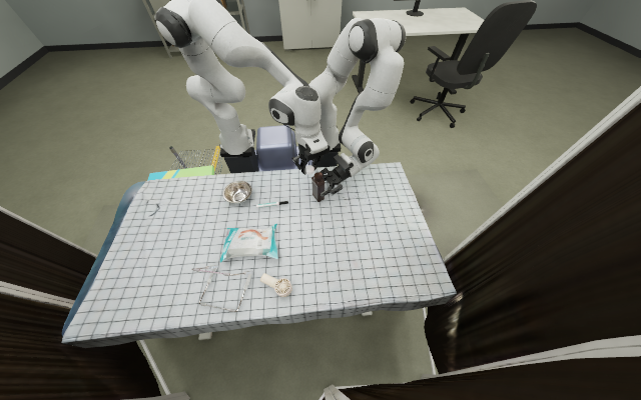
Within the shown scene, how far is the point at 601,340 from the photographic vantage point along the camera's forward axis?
0.412 meters

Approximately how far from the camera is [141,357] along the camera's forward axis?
1141mm

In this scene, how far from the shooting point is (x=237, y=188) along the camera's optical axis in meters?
1.142

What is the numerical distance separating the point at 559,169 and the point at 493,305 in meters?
0.425

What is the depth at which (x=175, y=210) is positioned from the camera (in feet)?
3.546

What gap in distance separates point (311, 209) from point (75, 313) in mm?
946

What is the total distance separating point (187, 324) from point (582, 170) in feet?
3.980

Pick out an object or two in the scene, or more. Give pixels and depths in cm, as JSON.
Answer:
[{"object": "silver metal bowl", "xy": [234, 193], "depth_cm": 113.6}]

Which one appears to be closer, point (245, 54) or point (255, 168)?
point (245, 54)

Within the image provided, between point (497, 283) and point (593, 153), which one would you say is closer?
point (593, 153)

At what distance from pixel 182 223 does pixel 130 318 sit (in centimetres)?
38.8

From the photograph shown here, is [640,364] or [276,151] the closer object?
[640,364]

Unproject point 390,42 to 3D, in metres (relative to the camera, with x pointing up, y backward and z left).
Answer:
(0.517, -0.758, -0.228)

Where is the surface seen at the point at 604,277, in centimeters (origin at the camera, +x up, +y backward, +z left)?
(-13.8, -41.1, -50.4)

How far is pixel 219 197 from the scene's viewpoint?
112.6 centimetres

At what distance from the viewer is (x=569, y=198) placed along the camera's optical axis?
56.3 centimetres

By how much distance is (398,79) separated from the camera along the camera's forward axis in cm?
78.3

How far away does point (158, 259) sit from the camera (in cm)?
94.2
